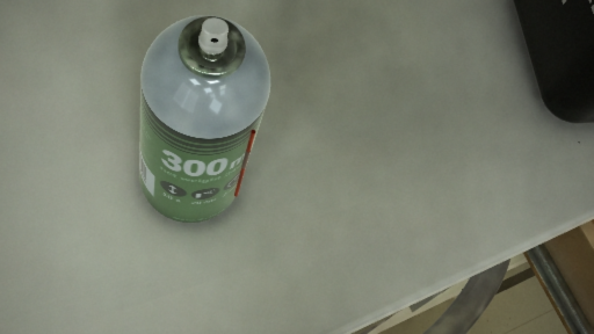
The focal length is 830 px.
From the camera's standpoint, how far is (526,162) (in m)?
0.60

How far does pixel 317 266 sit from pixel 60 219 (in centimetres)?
16.6

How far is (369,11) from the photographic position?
0.62 metres

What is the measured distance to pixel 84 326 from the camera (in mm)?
506

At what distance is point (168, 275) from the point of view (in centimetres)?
52.6

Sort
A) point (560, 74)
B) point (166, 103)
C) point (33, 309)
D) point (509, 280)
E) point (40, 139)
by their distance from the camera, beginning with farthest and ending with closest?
point (509, 280)
point (560, 74)
point (40, 139)
point (33, 309)
point (166, 103)

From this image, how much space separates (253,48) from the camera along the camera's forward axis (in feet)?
1.33

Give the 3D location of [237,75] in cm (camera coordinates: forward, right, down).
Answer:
(39.5, -2.8, -4.3)

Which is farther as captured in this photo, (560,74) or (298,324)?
(560,74)

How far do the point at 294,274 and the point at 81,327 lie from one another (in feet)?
0.45

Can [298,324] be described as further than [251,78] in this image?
Yes

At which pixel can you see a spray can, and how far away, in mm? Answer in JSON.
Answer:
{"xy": [209, 100], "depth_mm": 394}

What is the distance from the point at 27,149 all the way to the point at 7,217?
47 mm

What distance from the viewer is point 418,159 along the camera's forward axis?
58.7cm

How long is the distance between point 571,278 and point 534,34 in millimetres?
225

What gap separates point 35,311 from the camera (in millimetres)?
504

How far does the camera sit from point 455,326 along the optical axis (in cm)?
62.9

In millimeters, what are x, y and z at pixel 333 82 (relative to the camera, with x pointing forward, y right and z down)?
(597, 26, -60)
